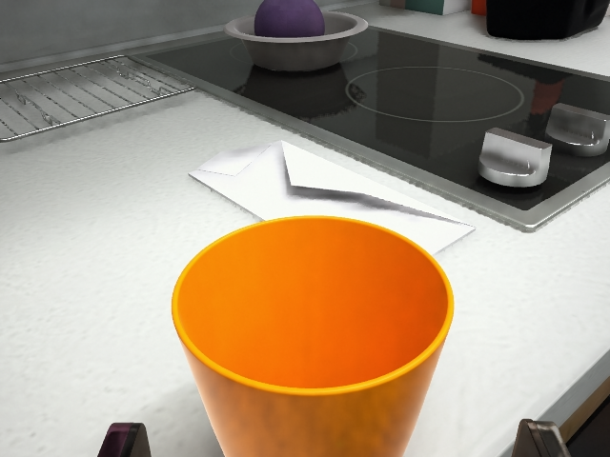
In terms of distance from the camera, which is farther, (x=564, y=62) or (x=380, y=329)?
(x=564, y=62)

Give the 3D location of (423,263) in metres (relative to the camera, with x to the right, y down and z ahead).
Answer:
(0.035, 0.010, 0.164)

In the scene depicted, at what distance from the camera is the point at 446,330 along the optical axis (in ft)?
0.45

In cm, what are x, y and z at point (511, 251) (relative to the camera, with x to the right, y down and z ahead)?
(11.0, 1.2, 30.2)

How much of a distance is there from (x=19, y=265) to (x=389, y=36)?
1.770ft

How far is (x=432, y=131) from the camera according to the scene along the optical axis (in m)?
0.43

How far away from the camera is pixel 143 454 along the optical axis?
126 mm

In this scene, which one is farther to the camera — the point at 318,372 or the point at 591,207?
the point at 591,207

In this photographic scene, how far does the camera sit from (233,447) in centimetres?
14.8

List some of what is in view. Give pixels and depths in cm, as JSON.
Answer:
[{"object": "grey bowl", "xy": [305, 57], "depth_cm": 55.2}, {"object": "metal wire rack", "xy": [22, 77], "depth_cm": 54.9}, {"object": "stove knob", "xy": [525, 167], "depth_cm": 34.3}, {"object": "orange cup", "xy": [356, 304], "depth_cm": 19.1}]

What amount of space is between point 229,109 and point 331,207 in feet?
0.65

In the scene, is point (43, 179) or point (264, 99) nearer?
point (43, 179)

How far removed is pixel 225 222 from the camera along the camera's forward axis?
333mm

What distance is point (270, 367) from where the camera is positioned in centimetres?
20.0

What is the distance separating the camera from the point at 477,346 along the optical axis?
0.24 m

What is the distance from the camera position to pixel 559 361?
23.4 cm

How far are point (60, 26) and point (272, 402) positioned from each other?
24.97 inches

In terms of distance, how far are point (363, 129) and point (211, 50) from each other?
291 mm
